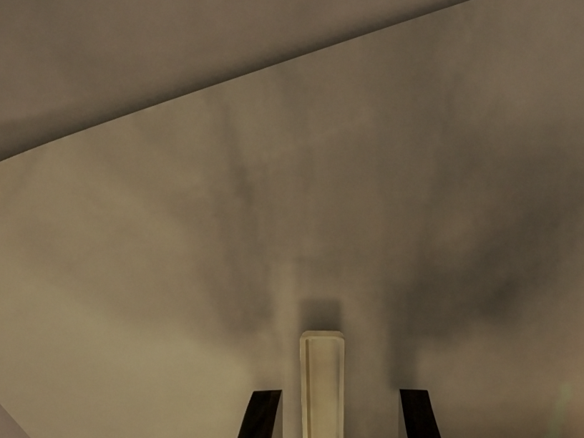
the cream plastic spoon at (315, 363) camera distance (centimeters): 15
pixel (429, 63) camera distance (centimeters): 11
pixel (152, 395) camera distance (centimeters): 17
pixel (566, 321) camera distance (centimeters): 15
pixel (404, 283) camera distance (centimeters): 14
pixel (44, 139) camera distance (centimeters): 13
